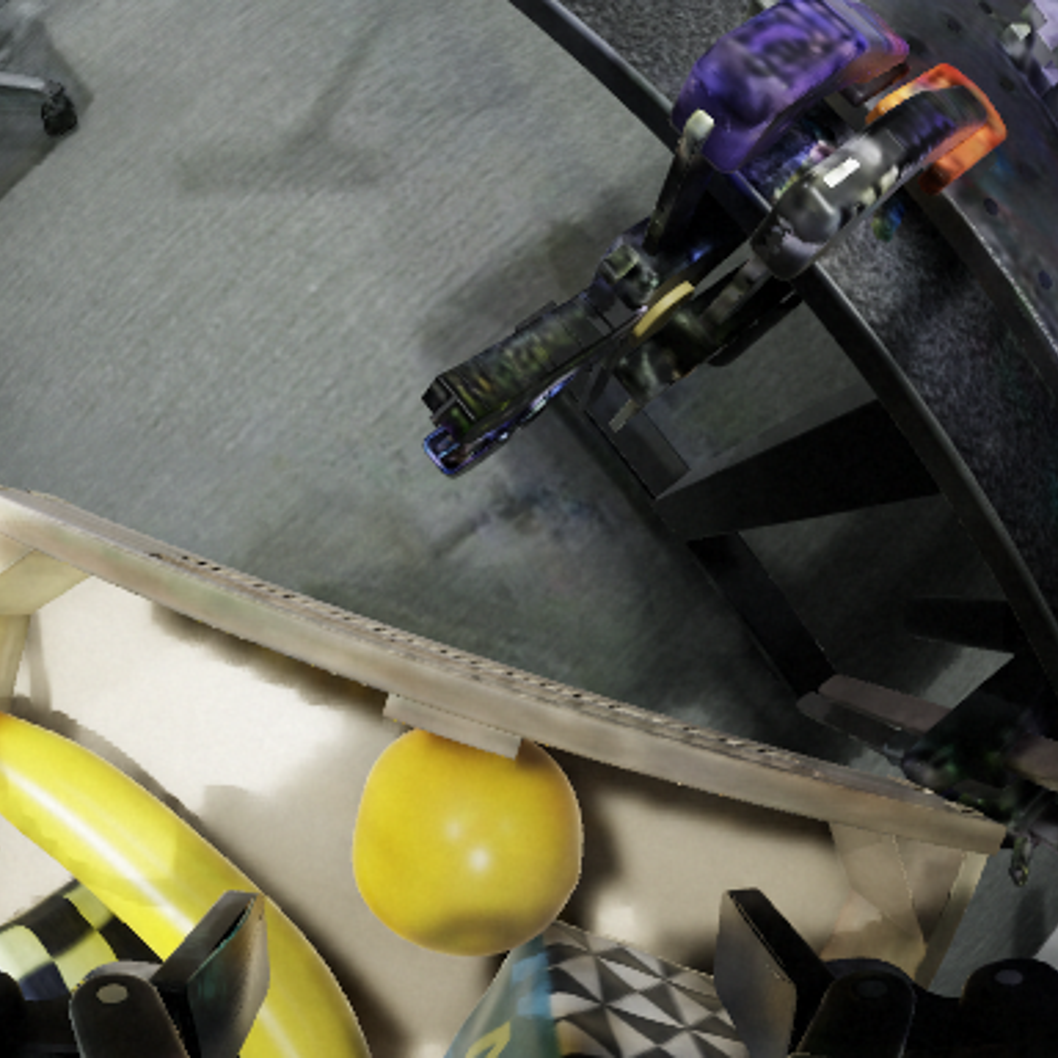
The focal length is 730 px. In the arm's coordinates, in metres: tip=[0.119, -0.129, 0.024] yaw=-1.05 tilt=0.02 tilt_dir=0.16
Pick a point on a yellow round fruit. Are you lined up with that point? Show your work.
Yellow round fruit: at (491, 849)
Going straight down, the gripper lands at: (491, 876)
Error right in the image ≈ 0.000 m
Error up in the image ≈ 0.006 m
Image right, in the arm's axes = (cos(yaw), sin(yaw)) = (cos(-1.05), sin(-1.05)) = (0.498, -0.867)
Image up, in the arm's axes = (-sin(yaw), cos(yaw)) = (0.867, 0.498)
Move = error right * image right + error up * image up = 0.000 * (0.498, -0.867) + 0.006 * (0.867, 0.498) = (0.005, 0.003) m
Target = tip + move = (0.119, -0.129) + (0.005, 0.003) = (0.124, -0.126) m
Distance to move = sqrt(0.005^2 + 0.003^2) = 0.006 m
Lined up (within 0.02 m)? 0.006 < 0.02, so yes
